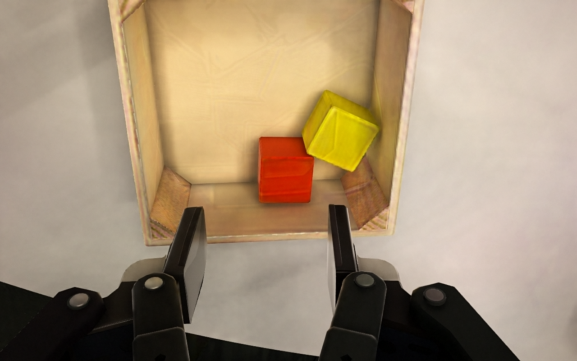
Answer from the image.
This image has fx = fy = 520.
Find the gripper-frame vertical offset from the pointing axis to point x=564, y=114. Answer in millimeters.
The up/down offset of point x=564, y=114 from the tool axis, in the gripper's frame, is 18 millimeters down.
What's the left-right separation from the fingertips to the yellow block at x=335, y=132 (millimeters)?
I'd say 33 millimeters right.
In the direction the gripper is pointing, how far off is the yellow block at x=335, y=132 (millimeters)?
I'd say 98 millimeters.
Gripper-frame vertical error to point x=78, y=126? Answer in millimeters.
In gripper coordinates, the vertical correction needed to align with point x=78, y=126 is 14 millimeters down.
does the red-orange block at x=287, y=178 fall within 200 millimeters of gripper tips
yep
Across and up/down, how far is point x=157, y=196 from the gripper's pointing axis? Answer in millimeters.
To center point x=157, y=196 on the tool axis, the gripper moves 62 millimeters left and 39 millimeters down.
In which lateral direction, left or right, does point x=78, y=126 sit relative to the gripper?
Left, as far as I can tell.
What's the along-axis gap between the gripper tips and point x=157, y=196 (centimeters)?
Looks like 8.2 centimeters.
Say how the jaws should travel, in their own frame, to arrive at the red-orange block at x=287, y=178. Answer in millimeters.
Move 7 millimeters right, 35 millimeters down and 94 millimeters forward.
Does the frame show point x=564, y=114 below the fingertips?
Nope.
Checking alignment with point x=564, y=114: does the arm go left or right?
For point x=564, y=114, it's right.
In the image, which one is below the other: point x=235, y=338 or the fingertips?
In the image, point x=235, y=338 is below the fingertips.
